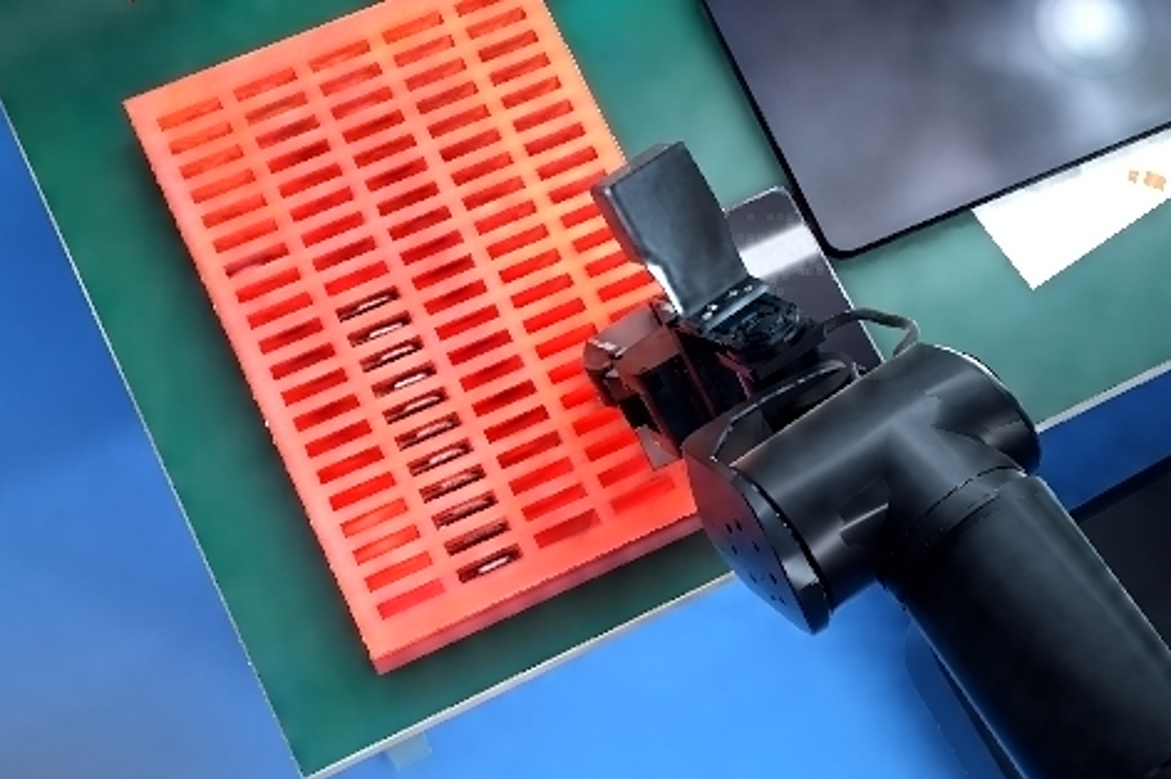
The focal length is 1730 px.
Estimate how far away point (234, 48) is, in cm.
110.0
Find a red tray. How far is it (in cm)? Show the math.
Location: (408, 164)
Edges: (325, 25), (576, 585)
Apparent size = sqrt((576 - 325)**2 + (585 - 25)**2) = 614 px
Physical size ~ 37.9 cm
Depth = focal length * physical size / apparent size = 1730 * 37.9 / 614 = 106.8 cm
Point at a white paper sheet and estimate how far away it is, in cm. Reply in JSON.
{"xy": [1082, 202], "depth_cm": 111.6}
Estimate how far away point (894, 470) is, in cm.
68.4
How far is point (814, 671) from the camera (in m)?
1.830
